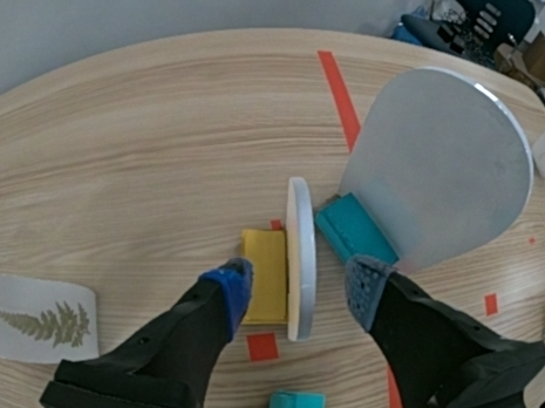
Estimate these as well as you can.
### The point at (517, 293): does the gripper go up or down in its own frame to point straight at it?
Shift down.

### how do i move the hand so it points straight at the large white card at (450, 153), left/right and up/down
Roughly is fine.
You'd go 7 centimetres right and 5 centimetres up.

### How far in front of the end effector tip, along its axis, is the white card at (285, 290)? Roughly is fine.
3 centimetres along the approach axis.

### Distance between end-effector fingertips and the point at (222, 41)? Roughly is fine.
33 centimetres.

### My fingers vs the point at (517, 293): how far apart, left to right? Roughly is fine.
Around 25 centimetres right.

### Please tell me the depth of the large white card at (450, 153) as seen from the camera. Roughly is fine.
Its depth is about 10 centimetres.

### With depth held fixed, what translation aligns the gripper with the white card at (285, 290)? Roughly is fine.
It needs 0 centimetres left and 4 centimetres down.

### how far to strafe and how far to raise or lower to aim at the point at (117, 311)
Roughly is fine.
Roughly 13 centimetres left and 7 centimetres down.

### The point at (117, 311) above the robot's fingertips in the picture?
No.

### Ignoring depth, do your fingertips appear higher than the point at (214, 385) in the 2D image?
Yes.

